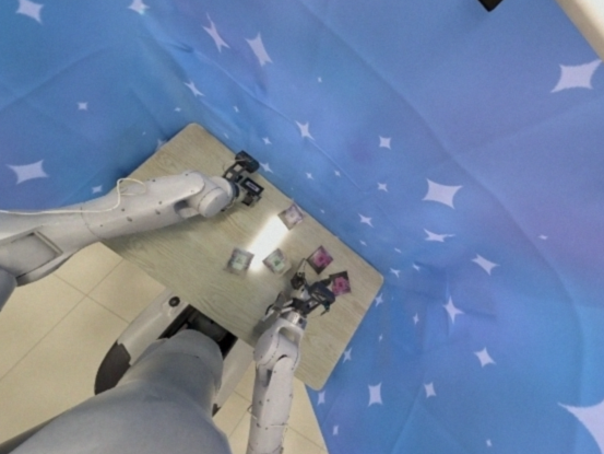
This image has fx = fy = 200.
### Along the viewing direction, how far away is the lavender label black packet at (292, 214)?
Approximately 80.6 cm.

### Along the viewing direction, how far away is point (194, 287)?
Approximately 72.7 cm.

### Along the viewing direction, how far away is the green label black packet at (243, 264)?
Approximately 75.7 cm.

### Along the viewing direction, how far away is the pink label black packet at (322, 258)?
Approximately 81.6 cm.

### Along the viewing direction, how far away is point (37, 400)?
Approximately 122.1 cm.

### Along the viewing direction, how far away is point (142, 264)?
Approximately 70.3 cm.

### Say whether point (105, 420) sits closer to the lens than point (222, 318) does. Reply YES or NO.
YES.

